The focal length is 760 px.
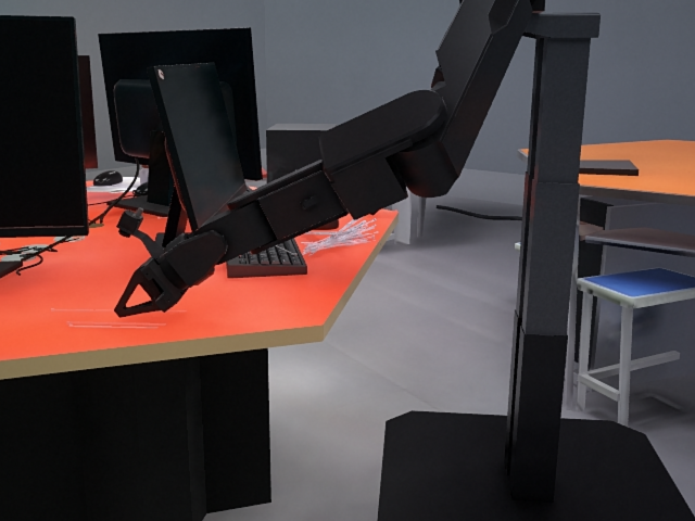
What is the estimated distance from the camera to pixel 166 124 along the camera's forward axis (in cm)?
119.3

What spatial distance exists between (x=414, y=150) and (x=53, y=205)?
0.598 m

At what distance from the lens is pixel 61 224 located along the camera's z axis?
118.6cm

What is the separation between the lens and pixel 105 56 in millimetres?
1957

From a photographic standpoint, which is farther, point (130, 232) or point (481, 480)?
point (481, 480)

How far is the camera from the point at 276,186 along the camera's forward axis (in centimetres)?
99.8

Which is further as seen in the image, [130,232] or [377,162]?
[130,232]

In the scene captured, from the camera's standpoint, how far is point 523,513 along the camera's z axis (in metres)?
1.475

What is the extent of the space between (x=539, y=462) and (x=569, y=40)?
2.597 feet

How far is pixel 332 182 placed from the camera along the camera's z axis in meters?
0.950

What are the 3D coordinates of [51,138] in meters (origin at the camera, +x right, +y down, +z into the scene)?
(-0.452, -0.187, 1.154)

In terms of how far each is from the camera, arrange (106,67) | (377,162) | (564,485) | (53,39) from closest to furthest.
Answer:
1. (377,162)
2. (53,39)
3. (564,485)
4. (106,67)

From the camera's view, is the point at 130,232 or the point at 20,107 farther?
the point at 20,107

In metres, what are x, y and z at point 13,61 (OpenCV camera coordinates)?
(-0.495, -0.296, 1.119)

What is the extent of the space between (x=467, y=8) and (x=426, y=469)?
977 mm

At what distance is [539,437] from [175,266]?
829mm

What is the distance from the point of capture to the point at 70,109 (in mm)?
1149

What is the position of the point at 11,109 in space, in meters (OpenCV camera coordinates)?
(-0.505, -0.228, 1.134)

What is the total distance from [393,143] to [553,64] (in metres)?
0.519

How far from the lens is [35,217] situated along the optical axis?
3.861 ft

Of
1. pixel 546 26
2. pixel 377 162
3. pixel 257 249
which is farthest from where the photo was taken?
pixel 546 26

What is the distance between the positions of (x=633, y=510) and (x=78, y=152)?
121.3 centimetres

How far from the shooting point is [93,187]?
2103mm
